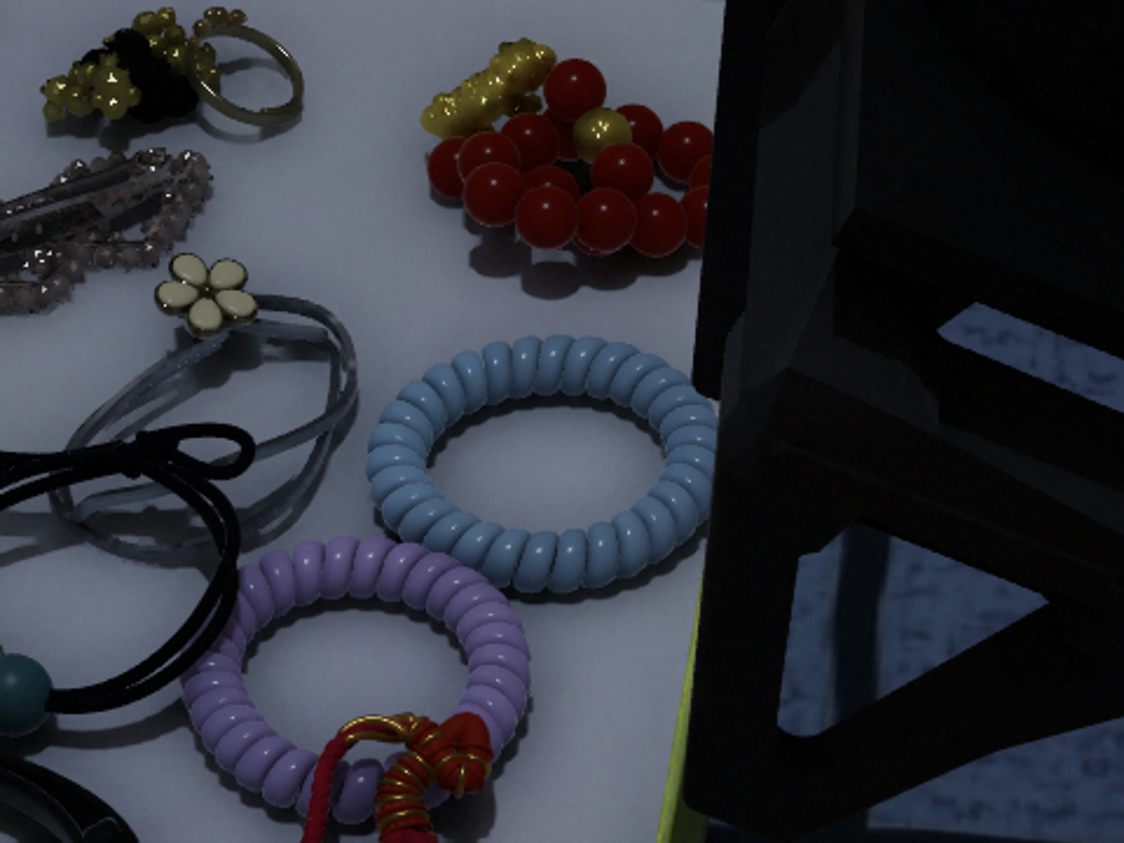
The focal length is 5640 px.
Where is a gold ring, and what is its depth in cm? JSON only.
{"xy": [218, 22], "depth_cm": 95.3}
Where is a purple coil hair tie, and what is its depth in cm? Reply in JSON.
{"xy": [462, 602], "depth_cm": 85.1}
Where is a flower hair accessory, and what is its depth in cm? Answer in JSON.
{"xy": [230, 307], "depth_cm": 89.8}
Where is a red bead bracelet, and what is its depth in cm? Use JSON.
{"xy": [509, 165], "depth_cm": 91.8}
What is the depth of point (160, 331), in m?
0.91
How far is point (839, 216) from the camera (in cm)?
58.4
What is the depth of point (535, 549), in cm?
85.9
